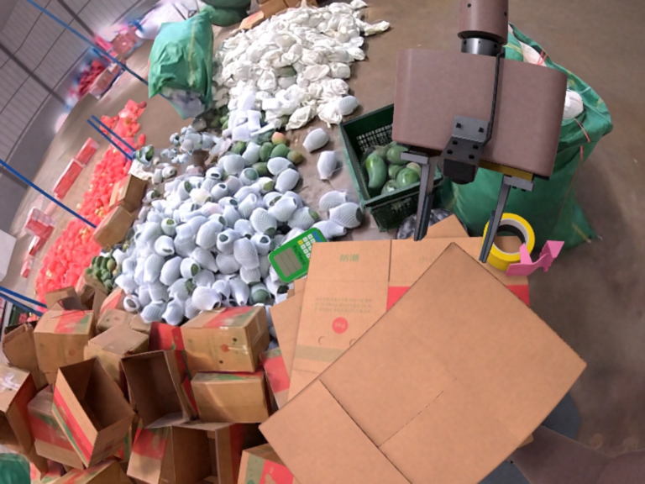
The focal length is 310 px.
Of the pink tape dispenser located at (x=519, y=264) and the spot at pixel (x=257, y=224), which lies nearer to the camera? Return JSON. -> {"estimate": "pink tape dispenser located at (x=519, y=264)"}
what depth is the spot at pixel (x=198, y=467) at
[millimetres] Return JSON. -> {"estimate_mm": 998}
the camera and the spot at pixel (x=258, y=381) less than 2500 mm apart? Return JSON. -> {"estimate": true}
